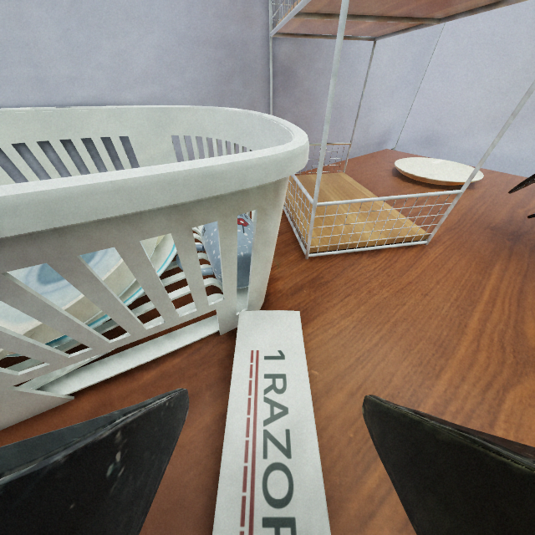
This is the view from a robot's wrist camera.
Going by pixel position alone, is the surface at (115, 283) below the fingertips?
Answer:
no
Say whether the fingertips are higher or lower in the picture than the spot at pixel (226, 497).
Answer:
higher
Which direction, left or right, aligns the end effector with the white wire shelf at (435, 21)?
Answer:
right
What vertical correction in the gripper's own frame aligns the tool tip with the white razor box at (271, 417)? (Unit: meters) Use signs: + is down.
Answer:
0.051
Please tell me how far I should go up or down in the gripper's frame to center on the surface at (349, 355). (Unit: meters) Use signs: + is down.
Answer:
0.060
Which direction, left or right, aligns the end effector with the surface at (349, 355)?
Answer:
right
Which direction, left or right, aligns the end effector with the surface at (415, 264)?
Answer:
right
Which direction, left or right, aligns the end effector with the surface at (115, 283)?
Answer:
left
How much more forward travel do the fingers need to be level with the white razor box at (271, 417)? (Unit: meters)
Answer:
0.021
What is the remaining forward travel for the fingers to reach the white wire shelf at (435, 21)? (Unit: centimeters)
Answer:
26.4
